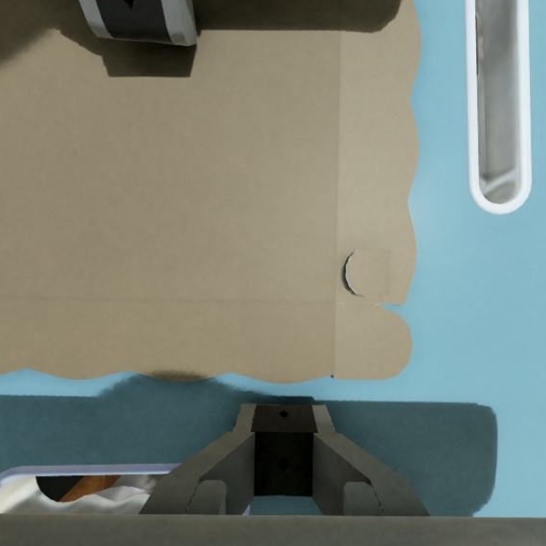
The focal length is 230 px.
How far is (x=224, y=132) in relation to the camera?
89mm

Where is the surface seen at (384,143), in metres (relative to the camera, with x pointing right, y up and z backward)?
(0.043, 0.048, -0.085)

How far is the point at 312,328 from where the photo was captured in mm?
85

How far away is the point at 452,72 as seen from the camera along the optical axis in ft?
0.281

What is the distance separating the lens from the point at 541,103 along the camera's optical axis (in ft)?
0.273

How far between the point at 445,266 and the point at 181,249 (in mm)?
100

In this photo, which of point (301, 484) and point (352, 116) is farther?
point (352, 116)

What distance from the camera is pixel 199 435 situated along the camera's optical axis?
9.0 cm

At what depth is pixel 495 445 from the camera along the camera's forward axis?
82 millimetres

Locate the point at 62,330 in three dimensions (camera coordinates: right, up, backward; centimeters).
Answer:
(-7.9, -2.2, -9.2)

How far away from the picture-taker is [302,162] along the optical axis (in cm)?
8.7

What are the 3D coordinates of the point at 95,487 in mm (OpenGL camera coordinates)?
(-261, -319, -349)

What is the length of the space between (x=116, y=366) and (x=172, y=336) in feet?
0.080

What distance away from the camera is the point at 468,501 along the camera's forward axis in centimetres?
8.2

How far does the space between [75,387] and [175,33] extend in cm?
13.0

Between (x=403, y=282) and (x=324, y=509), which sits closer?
(x=324, y=509)

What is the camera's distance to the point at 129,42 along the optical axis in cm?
9.2

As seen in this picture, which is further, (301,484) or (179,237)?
(179,237)

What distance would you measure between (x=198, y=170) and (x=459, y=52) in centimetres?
10.8

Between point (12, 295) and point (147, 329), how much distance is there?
53 millimetres

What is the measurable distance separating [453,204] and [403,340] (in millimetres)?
56
